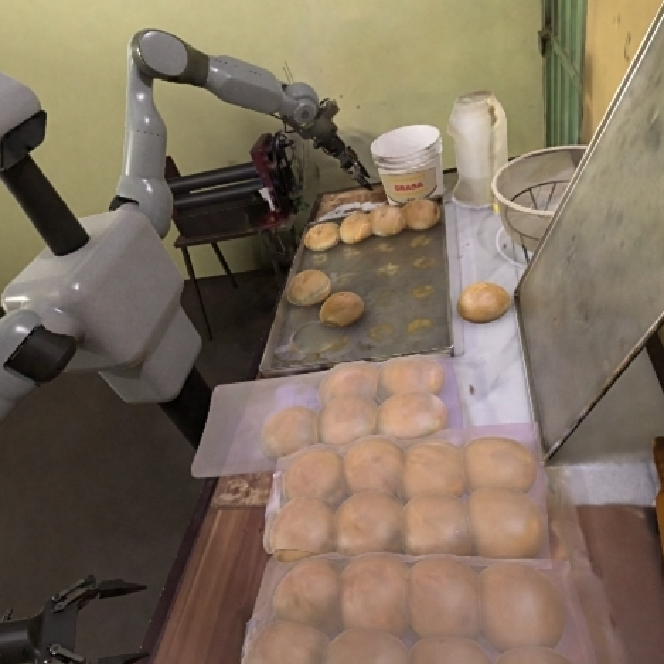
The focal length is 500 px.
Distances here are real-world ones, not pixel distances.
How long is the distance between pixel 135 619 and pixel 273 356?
1.34 metres

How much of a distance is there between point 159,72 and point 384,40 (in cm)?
168.0

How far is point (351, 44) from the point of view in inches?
95.13

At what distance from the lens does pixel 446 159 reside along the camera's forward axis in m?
2.71

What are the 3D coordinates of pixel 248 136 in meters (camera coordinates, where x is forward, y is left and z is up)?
(2.841, 0.459, 1.102)

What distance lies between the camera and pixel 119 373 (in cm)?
109.8

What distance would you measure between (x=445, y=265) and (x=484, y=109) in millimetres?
419

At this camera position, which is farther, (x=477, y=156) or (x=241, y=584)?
(x=477, y=156)

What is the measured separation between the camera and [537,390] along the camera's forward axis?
0.91m

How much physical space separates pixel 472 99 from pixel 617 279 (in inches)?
34.75

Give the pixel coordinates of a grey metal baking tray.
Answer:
[397, 298]

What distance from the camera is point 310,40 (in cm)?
243.9

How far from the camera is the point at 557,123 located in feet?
7.33

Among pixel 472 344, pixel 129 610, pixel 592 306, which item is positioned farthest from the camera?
pixel 129 610

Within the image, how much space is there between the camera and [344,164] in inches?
52.93

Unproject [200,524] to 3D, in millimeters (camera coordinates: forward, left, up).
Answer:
(938, 242, -358)

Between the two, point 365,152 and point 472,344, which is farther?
point 365,152

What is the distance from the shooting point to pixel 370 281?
1341 mm

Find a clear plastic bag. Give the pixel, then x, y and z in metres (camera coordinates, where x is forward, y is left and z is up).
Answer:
[271,408], at (1.047, 0.123, -0.159)
